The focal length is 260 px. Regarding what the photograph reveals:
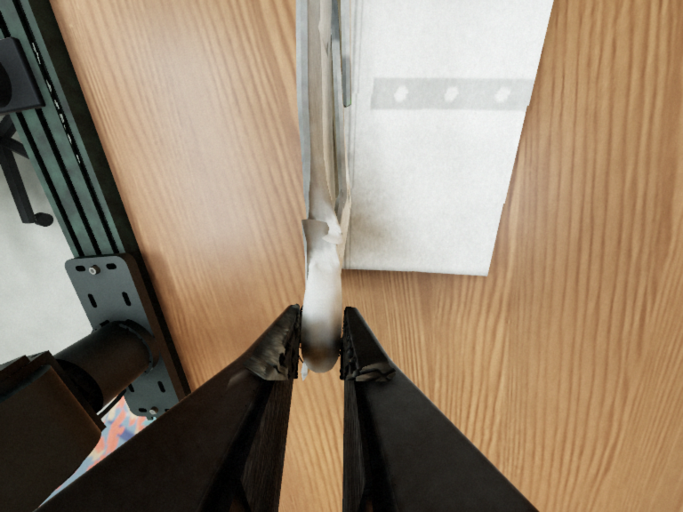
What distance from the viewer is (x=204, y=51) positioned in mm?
211

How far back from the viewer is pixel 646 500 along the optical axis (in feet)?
1.000

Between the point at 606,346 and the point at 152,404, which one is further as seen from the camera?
the point at 152,404

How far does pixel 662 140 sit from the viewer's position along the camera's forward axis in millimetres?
196

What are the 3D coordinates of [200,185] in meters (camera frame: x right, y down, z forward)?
(-0.131, -0.066, 0.246)

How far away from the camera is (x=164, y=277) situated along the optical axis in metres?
0.282

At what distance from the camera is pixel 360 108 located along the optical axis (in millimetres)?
203

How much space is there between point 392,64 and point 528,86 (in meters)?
0.098

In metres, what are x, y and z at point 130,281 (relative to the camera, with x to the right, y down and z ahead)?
(-0.205, 0.025, 0.255)

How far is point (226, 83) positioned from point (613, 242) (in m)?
0.348

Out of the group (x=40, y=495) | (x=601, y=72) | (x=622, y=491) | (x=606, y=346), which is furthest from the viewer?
(x=622, y=491)

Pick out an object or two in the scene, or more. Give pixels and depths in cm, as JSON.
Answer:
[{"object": "folded cloth", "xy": [405, 156], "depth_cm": 21.0}]

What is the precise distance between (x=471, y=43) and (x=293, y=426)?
0.418m

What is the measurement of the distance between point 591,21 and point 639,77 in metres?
0.053

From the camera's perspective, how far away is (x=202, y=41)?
20.9 centimetres

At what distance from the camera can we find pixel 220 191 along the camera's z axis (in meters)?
0.246

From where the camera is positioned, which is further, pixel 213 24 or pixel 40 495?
pixel 213 24

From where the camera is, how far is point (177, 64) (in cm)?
21.6
